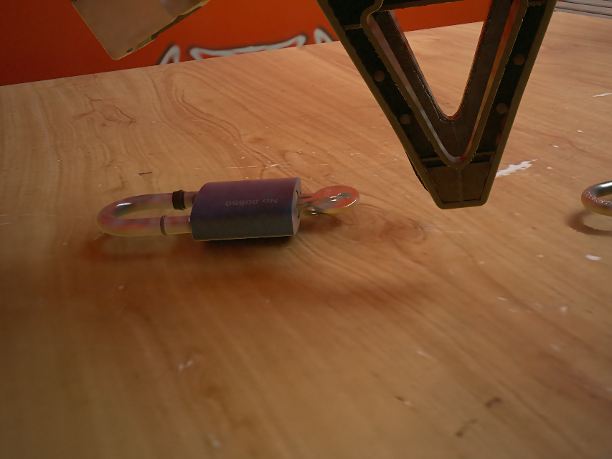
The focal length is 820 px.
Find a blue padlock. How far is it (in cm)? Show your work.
Pixel: (211, 218)
Edges: (96, 217), (296, 206)
Span in pixels = √((296 - 96)² + (217 - 206)²) = 200 px
Real span ≈ 7.1 cm
Distance from the camera = focal length × real span / span in pixels = 820 × 7.1 / 200 = 29.1 cm
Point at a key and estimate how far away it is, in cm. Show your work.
Pixel: (326, 196)
Edges: (296, 204), (359, 196)
Span in pixels = √((359 - 296)² + (204 - 196)²) = 64 px
Real span ≈ 2.2 cm
Distance from the camera = focal length × real span / span in pixels = 820 × 2.2 / 64 = 28.2 cm
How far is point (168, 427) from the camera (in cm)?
18.4
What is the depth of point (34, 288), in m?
0.259
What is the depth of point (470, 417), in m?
0.180
